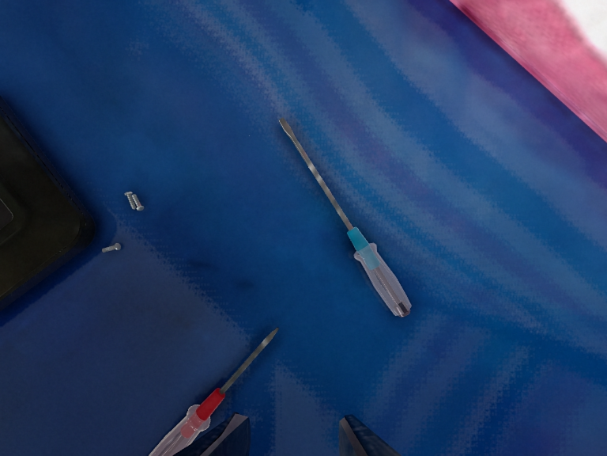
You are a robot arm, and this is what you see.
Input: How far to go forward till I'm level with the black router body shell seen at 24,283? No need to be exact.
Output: Roughly 0.07 metres.
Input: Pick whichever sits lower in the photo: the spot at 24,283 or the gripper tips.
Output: The gripper tips.
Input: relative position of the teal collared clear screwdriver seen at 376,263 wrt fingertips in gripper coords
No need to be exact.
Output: 0.04 metres to the right / 0.01 metres up / 0.08 metres forward.
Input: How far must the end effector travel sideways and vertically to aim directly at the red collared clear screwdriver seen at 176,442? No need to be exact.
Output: 0.06 metres to the left / 0.07 metres down.
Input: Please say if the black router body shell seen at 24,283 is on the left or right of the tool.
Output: Left.
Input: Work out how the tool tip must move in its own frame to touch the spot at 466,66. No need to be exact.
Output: 0.10 metres to the right / 0.12 metres up / 0.14 metres forward.
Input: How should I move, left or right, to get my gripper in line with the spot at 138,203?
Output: Left.
